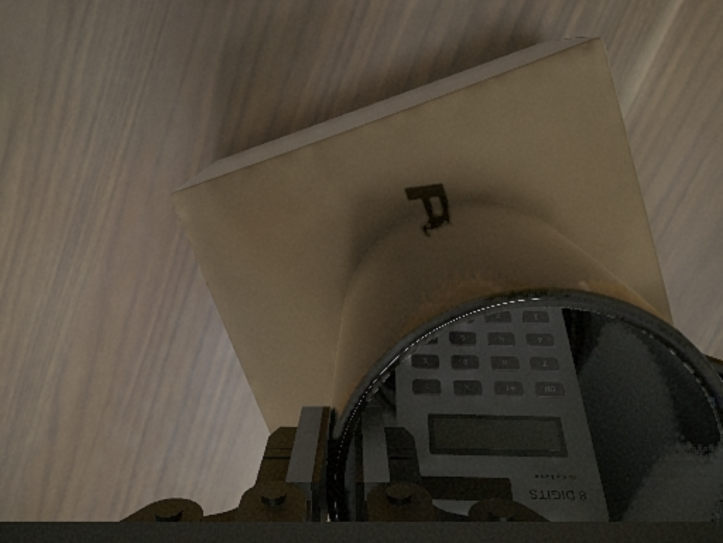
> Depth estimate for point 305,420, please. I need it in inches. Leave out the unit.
6.7
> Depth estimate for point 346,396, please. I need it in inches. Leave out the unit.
6.4
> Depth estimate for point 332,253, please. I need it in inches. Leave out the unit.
10.2
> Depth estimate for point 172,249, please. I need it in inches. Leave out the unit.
13.8
